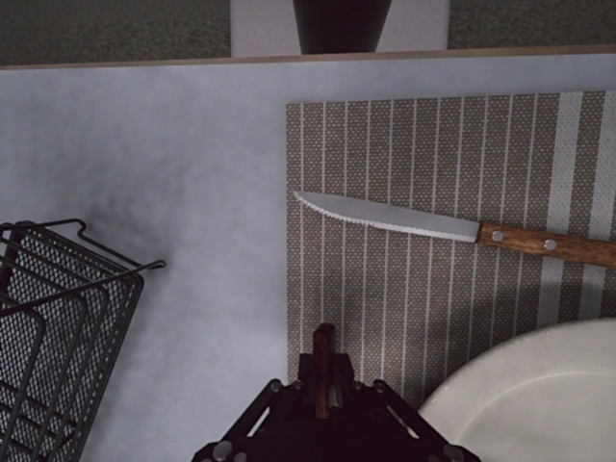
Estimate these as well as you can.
camera-to-spot at x=328, y=59 distance (cm)	16.1
measured depth of the wire cutlery basket at pixel x=17, y=307 (cm)	8.3
the spot at x=135, y=110 distance to camera (cm)	15.5
the spot at x=56, y=99 z distance from camera (cm)	15.8
lens-to-steak knife at pixel x=603, y=250 distance (cm)	13.0
depth of the spot at x=119, y=228 (cm)	16.4
range the spot at x=365, y=234 to the steak knife at pixel x=603, y=250 (cm)	12.5
deeper object, the spot at x=365, y=234 vs the spot at x=89, y=449	spot at x=89, y=449
